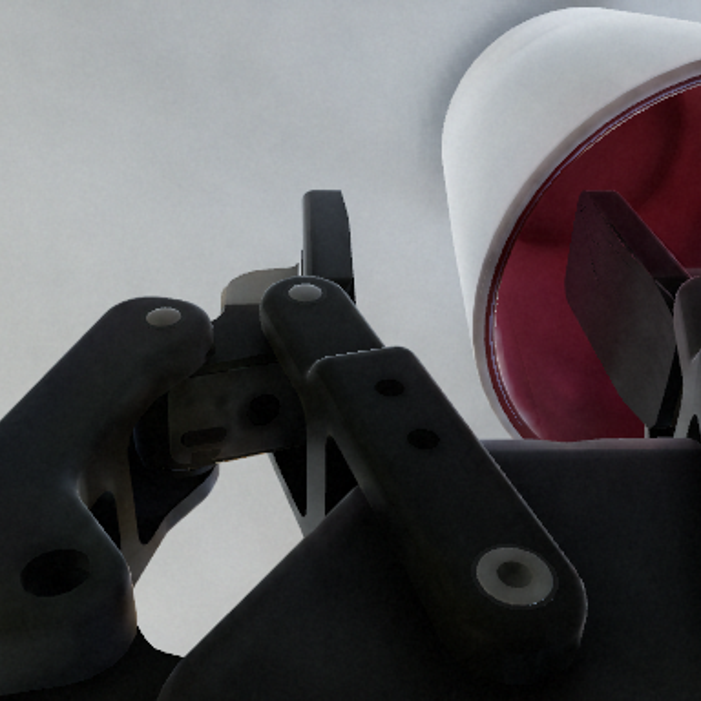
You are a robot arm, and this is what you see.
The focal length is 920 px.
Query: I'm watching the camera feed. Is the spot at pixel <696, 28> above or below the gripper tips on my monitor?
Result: above
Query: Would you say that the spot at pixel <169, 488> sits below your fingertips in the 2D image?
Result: yes
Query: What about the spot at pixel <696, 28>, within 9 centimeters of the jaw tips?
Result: yes
